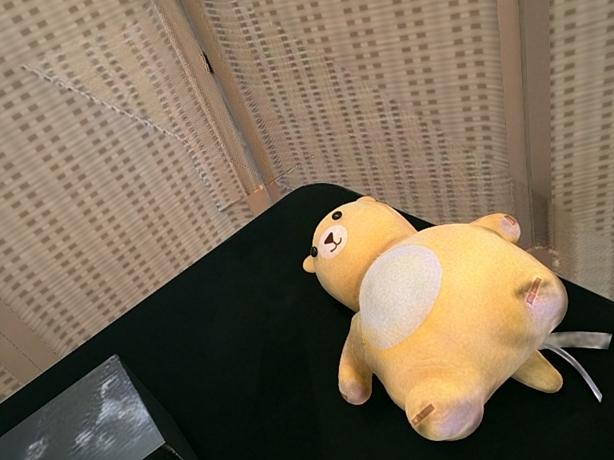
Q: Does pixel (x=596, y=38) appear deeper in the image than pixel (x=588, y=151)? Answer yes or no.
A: no
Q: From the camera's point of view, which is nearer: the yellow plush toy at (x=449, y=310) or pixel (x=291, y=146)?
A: the yellow plush toy at (x=449, y=310)
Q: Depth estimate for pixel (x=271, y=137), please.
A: 90.6 cm
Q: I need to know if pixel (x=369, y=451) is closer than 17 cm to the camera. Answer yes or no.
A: no
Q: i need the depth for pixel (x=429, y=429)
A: 25.7 cm
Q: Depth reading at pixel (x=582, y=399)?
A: 31.6 cm
